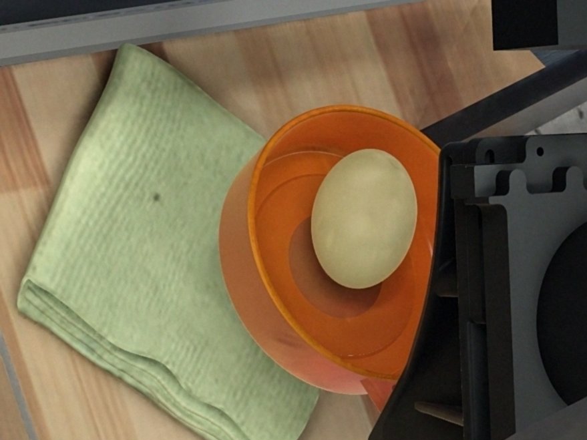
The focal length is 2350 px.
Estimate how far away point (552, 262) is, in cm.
62.0
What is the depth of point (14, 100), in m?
0.75
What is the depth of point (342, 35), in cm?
84.3
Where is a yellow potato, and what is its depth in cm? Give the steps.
Location: (362, 214)
Endpoints: (364, 149), (364, 287)
Size in pixels = 287 - 149 = 138 px
Physical size ≈ 4.4 cm
Depth = focal length · physical size / size in pixels = 2350 · 4.4 / 138 = 74.9 cm
